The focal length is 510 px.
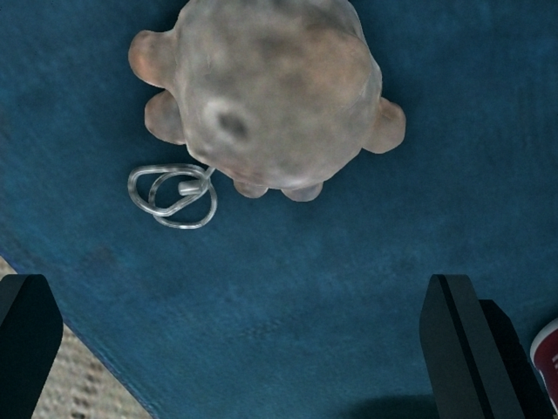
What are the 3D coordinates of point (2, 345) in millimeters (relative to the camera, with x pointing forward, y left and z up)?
(95, 52, -25)

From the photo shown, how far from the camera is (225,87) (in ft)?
0.41

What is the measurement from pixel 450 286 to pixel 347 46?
0.199ft

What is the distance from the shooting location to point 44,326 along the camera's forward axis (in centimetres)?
11.2

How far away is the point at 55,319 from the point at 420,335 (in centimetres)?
8.6

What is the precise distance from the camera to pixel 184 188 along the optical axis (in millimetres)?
190

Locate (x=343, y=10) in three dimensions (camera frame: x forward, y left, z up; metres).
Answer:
(0.133, -0.017, 0.052)

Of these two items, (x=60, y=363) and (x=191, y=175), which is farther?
(x=60, y=363)

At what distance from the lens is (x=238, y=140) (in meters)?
0.13

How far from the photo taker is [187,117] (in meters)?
0.14

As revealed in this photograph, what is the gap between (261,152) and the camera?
13.4 centimetres

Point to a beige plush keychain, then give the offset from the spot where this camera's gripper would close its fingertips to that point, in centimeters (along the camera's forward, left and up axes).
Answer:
[273,103], offset (0.4, -0.8, 4.3)

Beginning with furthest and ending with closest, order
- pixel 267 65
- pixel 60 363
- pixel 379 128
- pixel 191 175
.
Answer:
pixel 60 363
pixel 191 175
pixel 379 128
pixel 267 65

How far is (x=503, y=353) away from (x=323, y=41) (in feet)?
0.26

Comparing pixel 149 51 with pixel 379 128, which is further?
pixel 379 128

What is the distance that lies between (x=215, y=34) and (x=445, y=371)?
0.09m

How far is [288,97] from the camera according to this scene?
4.92 inches

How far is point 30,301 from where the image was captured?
106mm
